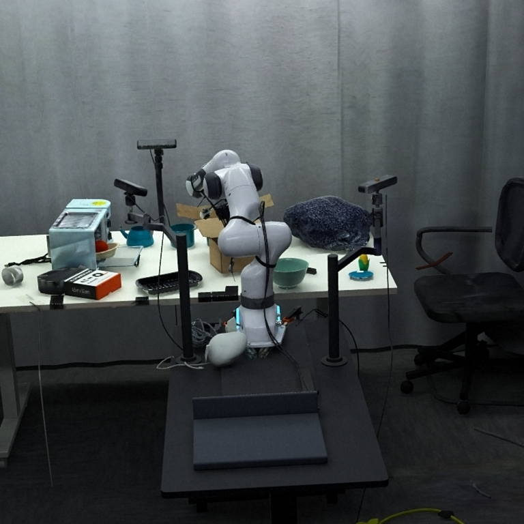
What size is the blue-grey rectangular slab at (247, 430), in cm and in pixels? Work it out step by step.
True size ≈ 36.7 cm
Edges: (193, 434), (320, 427)
Size in pixels = sqrt((320 - 193)^2 + (434 - 427)^2) = 127 px
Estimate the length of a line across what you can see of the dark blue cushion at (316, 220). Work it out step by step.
True size ≈ 37.0 cm
Edges: (284, 215), (369, 229)
Size in pixels = sqrt((369 - 284)^2 + (229 - 215)^2) = 86 px
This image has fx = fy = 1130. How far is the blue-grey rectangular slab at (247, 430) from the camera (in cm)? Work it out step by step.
Distance = focal length * true size / size in pixels = 1130 * 36.7 / 127 = 326.5 cm
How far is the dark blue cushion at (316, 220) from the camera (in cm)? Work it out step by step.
Distance = focal length * true size / size in pixels = 1130 * 37.0 / 86 = 486.2 cm
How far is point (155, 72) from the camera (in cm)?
515.2
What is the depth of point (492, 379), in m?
5.291
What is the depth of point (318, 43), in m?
5.142
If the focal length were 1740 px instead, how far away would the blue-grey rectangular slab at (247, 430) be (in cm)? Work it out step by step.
Distance = focal length * true size / size in pixels = 1740 * 36.7 / 127 = 502.8 cm
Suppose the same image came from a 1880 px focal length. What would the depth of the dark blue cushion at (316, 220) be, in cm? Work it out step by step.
Distance = focal length * true size / size in pixels = 1880 * 37.0 / 86 = 808.8 cm
